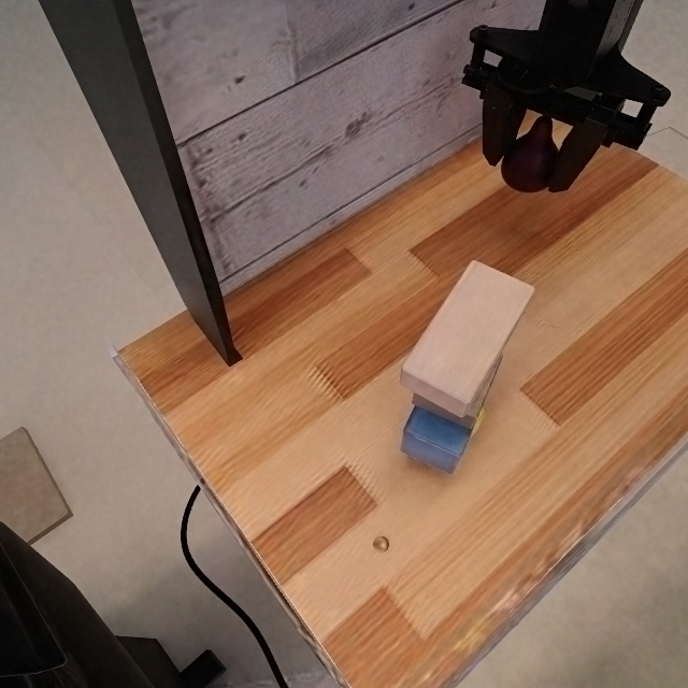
Relative to the camera, the plain wooden block located at column 483, row 296 sits at a depth of 23 cm.
Of the spot at column 659, row 396 and the blue block located at column 444, row 440, the shallower in depth is the blue block located at column 444, row 440.
The distance from the camera to the spot at column 520, row 75 comes out to 29 cm.
The spot at column 571, row 315 has a depth from the camera of 36 cm.
In this image, the depth of the spot at column 627, row 377 is roughly 34 cm.
